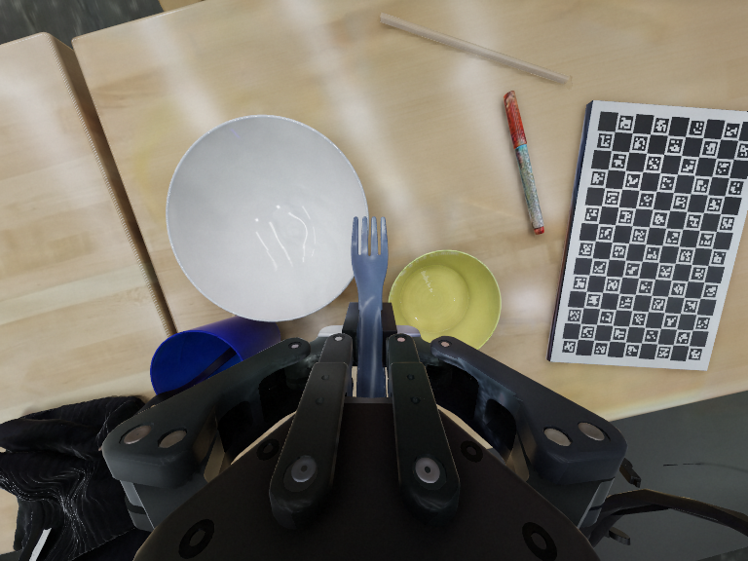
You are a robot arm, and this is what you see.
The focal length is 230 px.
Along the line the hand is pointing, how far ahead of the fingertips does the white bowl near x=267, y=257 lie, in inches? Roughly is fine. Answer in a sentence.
The gripper's remaining advance to be level with the white bowl near x=267, y=257 is 5 in.
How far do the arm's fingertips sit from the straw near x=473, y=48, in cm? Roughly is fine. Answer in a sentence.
The straw near x=473, y=48 sits 31 cm from the gripper's fingertips.
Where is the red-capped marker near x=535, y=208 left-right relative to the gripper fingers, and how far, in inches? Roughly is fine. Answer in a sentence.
The sideways correction needed to align the end effector with the red-capped marker near x=535, y=208 is 7 in to the right.
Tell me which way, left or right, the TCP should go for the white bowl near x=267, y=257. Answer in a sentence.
Compared with the jaws, the white bowl near x=267, y=257 is off to the left.
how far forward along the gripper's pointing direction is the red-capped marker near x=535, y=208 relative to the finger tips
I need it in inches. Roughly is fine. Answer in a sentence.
The approach-axis offset between the TCP and the red-capped marker near x=535, y=208 is 5 in.
